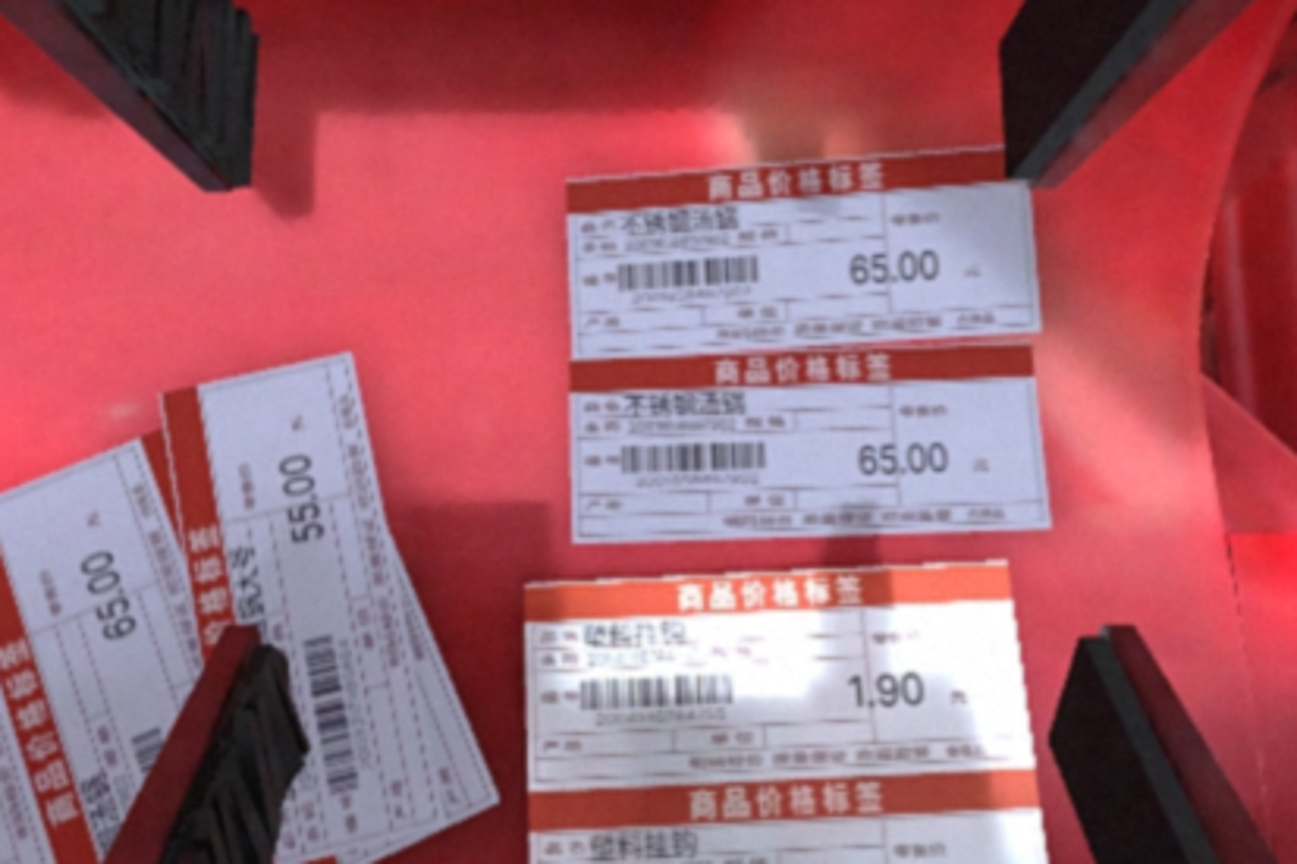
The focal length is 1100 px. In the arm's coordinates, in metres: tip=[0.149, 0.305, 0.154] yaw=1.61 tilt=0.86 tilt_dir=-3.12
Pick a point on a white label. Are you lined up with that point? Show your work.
White label: pixel (814, 463)
Going straight down, the gripper lands at: (656, 708)
Error right in the image: about 0.031 m
Error up in the image: about 0.048 m
Image right, in the arm's axes = (cos(yaw), sin(yaw)) = (cos(1.61), sin(1.61)) = (-0.039, 0.999)
Image up, in the arm's axes = (-sin(yaw), cos(yaw)) = (-0.999, -0.039)
Move = error right * image right + error up * image up = 0.031 * (-0.039, 0.999) + 0.048 * (-0.999, -0.039) = (-0.049, 0.029) m
Target = tip + move = (0.149, 0.305) + (-0.049, 0.029) = (0.100, 0.334) m
Distance to move = sqrt((-0.049)^2 + 0.029^2) = 0.057 m
Lined up (within 0.02 m)? 0.057 >= 0.02, so no
